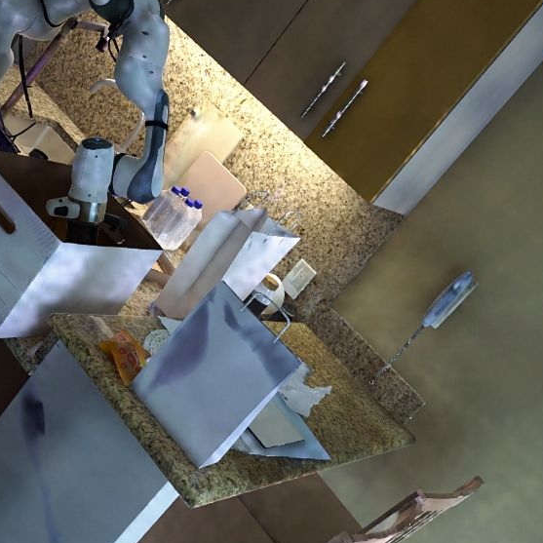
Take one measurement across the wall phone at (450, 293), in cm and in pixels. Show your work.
Real size ≈ 20.4 cm
Edge pixels: (423, 324), (470, 272)
Apparent size = √((470 - 423)² + (324 - 272)²) = 70 px
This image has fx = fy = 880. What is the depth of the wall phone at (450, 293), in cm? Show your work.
Depth = focal length × real size / apparent size = 880 × 20.4 / 70 = 256.5 cm
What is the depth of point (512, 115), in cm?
253.3
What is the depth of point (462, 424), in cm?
255.4
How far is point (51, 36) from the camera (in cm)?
227.2
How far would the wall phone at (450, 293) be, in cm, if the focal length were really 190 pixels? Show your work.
Depth = focal length × real size / apparent size = 190 × 20.4 / 70 = 55.4 cm
